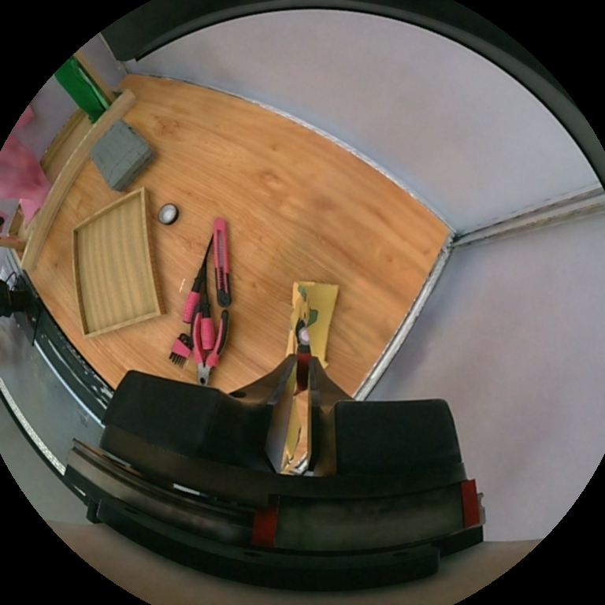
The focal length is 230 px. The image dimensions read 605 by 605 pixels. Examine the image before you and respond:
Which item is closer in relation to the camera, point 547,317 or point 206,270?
point 547,317

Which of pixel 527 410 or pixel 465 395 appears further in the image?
pixel 465 395

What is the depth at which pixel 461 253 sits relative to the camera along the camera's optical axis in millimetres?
450

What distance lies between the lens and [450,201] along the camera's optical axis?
39.3cm

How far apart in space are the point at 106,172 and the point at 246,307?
43.4 centimetres

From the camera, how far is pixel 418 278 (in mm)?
415

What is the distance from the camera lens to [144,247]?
1.199 feet

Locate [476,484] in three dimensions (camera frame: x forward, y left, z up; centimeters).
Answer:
(14.6, -19.1, -19.9)

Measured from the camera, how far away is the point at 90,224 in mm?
350

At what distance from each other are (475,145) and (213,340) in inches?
21.50

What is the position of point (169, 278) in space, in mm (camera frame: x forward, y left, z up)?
(379, 244, 44)

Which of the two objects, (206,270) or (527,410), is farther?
(206,270)

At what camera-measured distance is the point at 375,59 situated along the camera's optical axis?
0.196 metres

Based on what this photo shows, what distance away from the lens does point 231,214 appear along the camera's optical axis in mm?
386

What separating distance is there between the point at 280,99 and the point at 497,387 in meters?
0.658

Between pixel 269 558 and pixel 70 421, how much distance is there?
78.1 centimetres

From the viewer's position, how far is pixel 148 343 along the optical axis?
377 millimetres

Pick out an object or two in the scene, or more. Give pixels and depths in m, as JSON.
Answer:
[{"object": "wooden tray wall", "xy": [153, 281], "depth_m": 0.352}, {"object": "grey tool case", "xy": [120, 165], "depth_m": 0.316}]
